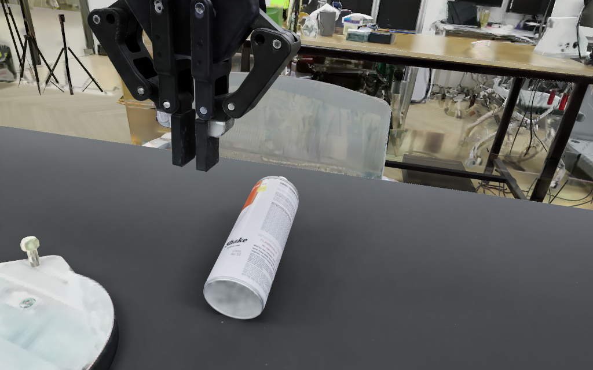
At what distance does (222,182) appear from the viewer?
560 millimetres

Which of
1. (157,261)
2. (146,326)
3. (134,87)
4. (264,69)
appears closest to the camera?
(264,69)

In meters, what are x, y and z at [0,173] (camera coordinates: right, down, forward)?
(-0.402, -0.015, 0.533)

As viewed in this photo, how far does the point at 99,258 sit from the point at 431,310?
0.33 metres

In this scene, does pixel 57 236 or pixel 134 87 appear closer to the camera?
pixel 134 87

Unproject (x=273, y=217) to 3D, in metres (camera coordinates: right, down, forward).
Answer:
(-0.021, 0.030, 0.368)

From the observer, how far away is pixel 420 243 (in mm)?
461

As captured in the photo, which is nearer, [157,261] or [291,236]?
[157,261]

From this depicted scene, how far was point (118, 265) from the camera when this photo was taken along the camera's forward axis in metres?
0.39

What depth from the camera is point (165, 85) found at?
0.806 ft

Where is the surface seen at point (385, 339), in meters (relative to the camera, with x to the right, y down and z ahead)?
(0.075, 0.130, 0.329)

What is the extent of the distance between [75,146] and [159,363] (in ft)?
1.53

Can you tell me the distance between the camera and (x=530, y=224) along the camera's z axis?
20.51 inches

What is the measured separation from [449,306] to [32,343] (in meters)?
0.34

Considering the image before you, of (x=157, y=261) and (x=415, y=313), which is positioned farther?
(x=157, y=261)

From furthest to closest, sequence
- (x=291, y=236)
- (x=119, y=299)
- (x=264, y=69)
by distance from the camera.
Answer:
(x=291, y=236) > (x=119, y=299) > (x=264, y=69)

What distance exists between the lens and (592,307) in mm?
384

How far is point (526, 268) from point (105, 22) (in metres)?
0.46

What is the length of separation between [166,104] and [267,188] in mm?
165

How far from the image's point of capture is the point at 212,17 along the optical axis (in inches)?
8.70

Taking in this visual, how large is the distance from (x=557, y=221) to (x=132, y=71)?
0.55m

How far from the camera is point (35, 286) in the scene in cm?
32.3

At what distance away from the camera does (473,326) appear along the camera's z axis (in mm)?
350
